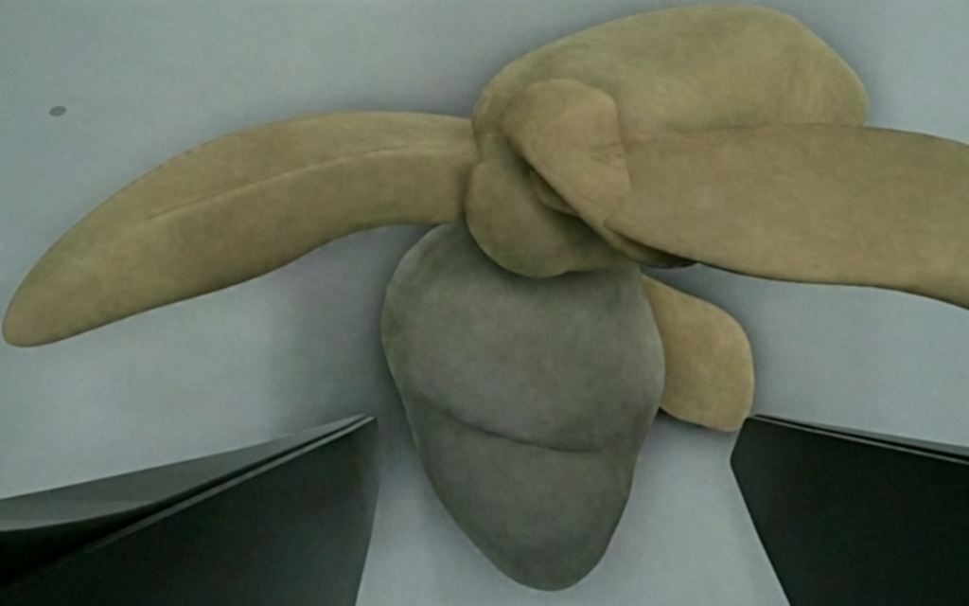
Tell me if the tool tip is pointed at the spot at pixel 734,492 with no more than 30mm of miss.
No.

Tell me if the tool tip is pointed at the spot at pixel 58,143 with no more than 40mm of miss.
No.

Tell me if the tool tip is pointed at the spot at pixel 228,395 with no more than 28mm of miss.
No.

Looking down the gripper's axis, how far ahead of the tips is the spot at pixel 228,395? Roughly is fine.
2cm.

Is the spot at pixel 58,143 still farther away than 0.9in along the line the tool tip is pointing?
Yes.

